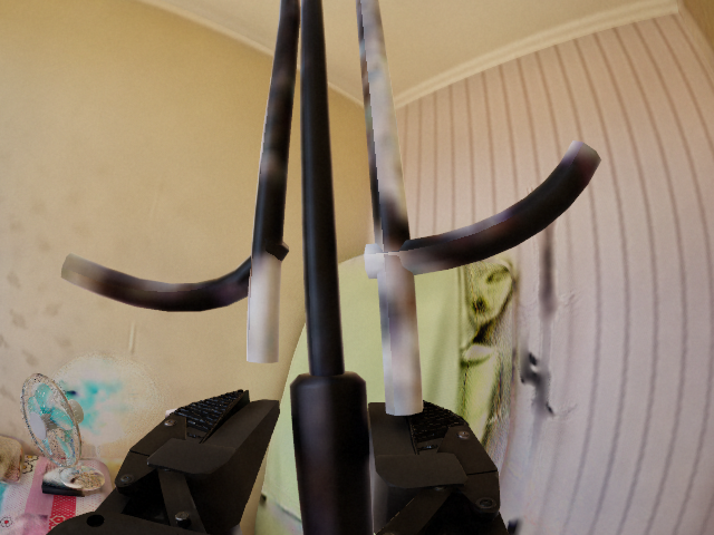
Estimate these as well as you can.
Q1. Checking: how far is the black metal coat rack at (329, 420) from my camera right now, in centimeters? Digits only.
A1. 12.4

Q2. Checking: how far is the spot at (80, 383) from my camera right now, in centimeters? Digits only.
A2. 100.9

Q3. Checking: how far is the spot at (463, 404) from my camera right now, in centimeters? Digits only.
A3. 104.7

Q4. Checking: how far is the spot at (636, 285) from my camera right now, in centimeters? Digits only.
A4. 101.1

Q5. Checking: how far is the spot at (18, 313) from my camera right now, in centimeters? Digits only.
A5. 85.2

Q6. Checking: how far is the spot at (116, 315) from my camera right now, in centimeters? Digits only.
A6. 115.6

